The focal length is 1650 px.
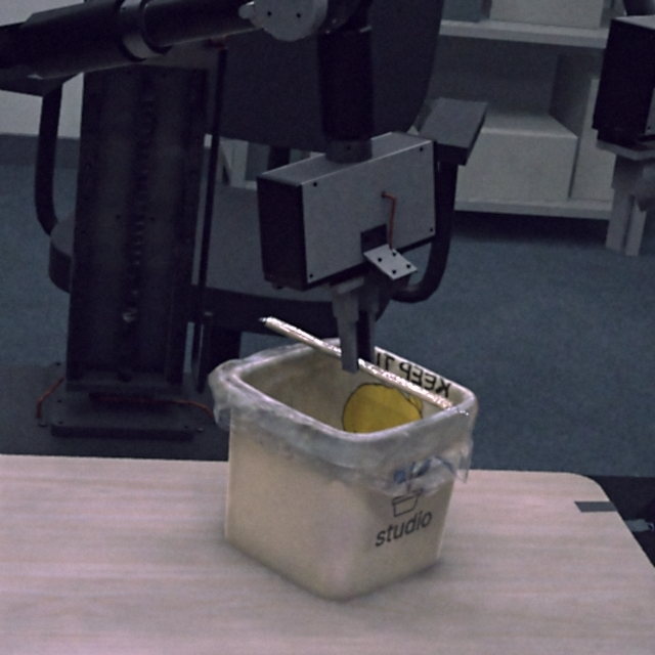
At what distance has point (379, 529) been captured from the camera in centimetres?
129.2

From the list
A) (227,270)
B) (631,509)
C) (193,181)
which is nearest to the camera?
(193,181)

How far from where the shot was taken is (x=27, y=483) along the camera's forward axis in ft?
4.666

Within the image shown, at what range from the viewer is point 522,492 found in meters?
1.517

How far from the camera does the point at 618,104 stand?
120.9 centimetres

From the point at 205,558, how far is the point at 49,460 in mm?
208

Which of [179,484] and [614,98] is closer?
[614,98]

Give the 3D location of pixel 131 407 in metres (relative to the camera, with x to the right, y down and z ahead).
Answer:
(-0.237, 0.097, 2.002)

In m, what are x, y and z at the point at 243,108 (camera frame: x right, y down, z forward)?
(-0.129, -0.335, 2.535)

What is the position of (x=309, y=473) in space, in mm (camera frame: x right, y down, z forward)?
(-14, 112, 1271)

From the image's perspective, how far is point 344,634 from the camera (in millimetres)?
1257

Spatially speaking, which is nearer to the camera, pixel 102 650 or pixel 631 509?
pixel 102 650

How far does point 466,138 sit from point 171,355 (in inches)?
20.31

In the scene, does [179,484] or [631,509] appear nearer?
[179,484]

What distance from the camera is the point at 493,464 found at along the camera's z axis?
2.893 meters

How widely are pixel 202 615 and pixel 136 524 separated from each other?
14.6 cm

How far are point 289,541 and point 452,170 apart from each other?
109.0cm

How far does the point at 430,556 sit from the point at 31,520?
0.330 metres

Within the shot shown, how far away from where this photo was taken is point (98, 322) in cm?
197.2

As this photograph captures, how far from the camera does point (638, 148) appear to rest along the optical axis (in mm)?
1222

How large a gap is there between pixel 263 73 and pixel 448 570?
130.9cm

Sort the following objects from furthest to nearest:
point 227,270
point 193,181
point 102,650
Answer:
point 227,270, point 193,181, point 102,650

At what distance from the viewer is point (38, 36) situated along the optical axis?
50.82 inches
